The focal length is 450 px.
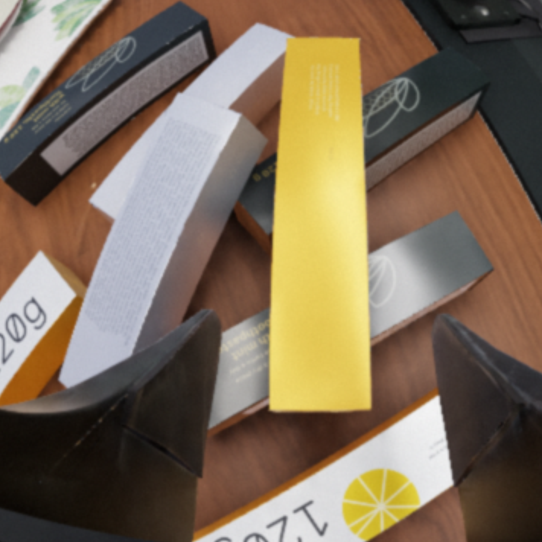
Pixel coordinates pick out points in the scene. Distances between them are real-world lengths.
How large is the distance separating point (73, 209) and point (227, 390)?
18.7cm

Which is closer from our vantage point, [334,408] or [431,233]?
[334,408]

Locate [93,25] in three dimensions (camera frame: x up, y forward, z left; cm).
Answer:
(23.7, 37.1, 18.0)

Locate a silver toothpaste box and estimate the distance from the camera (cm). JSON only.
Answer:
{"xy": [183, 183], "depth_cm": 20.9}

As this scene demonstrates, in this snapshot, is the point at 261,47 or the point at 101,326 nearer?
the point at 101,326

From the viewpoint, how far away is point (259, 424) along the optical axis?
0.804ft

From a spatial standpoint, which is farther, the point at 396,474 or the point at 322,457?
the point at 322,457

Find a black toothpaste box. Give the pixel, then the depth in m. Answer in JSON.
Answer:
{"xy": [454, 265], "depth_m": 0.215}

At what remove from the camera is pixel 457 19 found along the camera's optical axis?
0.307 metres

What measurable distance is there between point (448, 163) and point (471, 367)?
0.217 metres

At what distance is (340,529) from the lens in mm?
187

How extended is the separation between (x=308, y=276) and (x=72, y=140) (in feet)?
0.724

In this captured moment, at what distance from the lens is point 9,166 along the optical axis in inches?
10.67

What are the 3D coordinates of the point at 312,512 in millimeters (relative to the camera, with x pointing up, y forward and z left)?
(-115, 192, -17)

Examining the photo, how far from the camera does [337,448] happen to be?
23.6 centimetres

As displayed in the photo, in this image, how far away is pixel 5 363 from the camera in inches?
9.18

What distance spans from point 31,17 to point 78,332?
38.4 cm

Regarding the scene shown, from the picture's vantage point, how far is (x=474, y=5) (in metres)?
0.312

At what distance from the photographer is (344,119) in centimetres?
19.6
